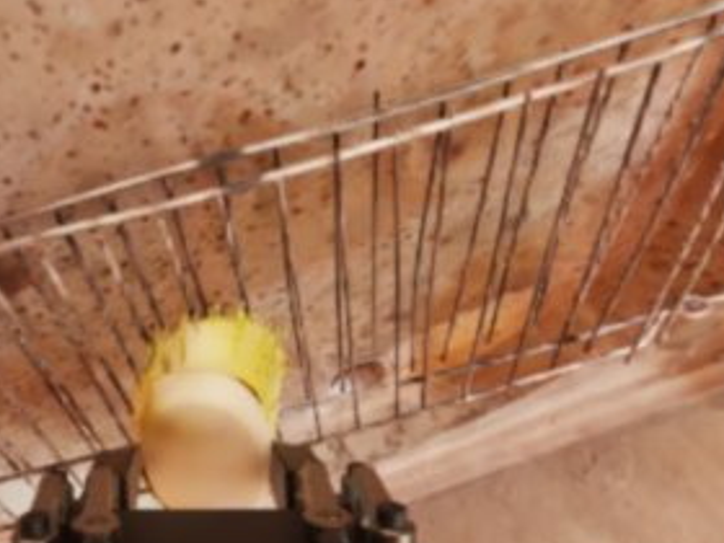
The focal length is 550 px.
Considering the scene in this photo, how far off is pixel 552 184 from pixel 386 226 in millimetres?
85

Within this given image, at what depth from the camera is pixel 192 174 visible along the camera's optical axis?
0.204m

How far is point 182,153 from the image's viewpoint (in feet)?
0.638

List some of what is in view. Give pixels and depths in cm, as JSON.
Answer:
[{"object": "yellow scrubbing brush", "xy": [226, 448], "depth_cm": 18.9}]

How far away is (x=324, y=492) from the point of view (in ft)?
0.453

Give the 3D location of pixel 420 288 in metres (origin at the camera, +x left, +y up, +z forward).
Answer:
(-0.023, -0.010, 0.344)

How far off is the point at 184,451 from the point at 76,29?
0.479 ft

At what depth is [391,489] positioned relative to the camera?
1.371ft

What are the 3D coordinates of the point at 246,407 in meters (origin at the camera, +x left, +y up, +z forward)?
(0.040, -0.045, 0.176)

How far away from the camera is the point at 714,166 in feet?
1.134

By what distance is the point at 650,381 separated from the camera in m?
0.422

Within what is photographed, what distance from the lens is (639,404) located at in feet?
1.407

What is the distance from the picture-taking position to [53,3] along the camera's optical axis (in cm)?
13.6
